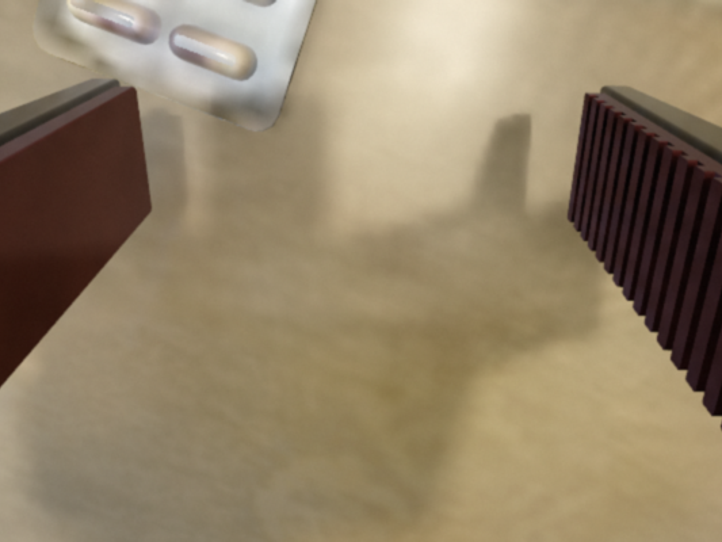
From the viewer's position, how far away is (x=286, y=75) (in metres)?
0.156

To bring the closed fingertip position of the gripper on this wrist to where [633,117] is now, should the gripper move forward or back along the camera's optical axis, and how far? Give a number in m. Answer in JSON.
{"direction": "back", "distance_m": 0.028}

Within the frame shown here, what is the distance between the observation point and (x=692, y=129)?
0.268ft

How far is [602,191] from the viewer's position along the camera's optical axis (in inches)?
3.92

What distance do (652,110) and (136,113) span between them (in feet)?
0.254

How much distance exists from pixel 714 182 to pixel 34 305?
0.073 meters

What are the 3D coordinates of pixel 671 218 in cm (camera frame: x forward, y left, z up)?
(7.6, -3.5, 0.6)

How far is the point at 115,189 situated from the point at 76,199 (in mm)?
14

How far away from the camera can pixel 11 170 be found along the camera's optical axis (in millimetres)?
72

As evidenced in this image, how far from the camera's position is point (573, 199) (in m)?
0.113

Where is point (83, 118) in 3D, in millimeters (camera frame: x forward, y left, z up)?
(90, 36, 20)

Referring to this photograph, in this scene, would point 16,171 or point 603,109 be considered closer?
point 16,171

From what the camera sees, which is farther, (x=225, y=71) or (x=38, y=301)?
(x=225, y=71)

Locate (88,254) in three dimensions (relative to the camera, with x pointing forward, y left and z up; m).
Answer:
(0.092, 0.036, 0.002)

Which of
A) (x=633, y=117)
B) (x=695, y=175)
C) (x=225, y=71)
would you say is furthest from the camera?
(x=225, y=71)

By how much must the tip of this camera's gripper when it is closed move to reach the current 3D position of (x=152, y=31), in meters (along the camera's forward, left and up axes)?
(0.030, 0.046, 0.030)

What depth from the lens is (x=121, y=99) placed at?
0.103 m

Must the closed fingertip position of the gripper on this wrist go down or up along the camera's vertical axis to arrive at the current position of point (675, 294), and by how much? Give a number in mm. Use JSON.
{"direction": "down", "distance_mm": 25}

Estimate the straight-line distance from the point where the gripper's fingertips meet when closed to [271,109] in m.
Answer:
0.046

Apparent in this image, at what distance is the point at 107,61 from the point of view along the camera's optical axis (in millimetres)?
156

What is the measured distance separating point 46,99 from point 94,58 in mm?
69

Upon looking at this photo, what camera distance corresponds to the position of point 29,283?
7.6cm

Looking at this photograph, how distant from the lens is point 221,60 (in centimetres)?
14.6

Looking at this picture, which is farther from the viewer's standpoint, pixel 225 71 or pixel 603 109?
pixel 225 71

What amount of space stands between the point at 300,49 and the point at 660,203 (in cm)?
9.9

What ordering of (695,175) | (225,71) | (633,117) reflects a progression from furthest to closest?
(225,71)
(633,117)
(695,175)

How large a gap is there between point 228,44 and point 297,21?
0.055 feet
